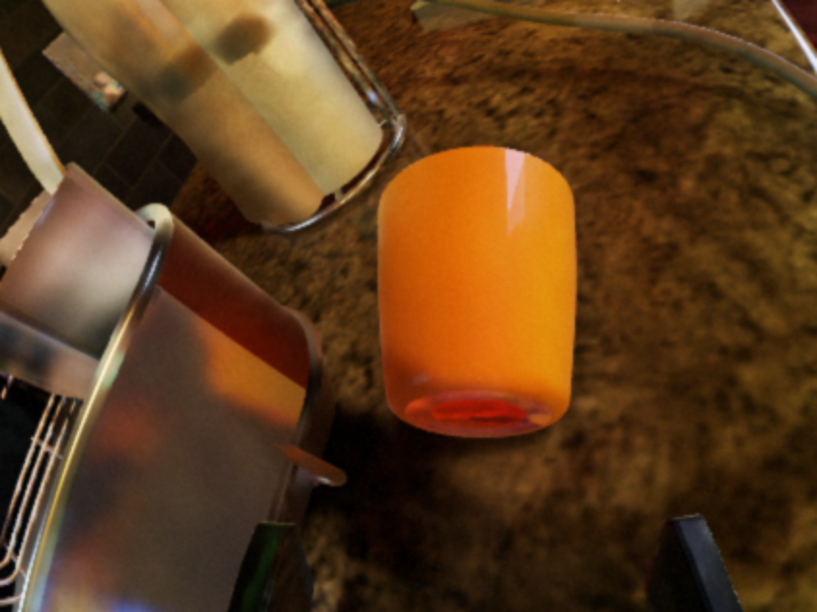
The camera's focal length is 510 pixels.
How wide does the orange plastic cup at x=442, y=291 measure (centimetres)? No need to be exact. 6
How long is the orange plastic cup at x=442, y=291, measured along its longest visible side (centimetres)? No need to be exact. 10
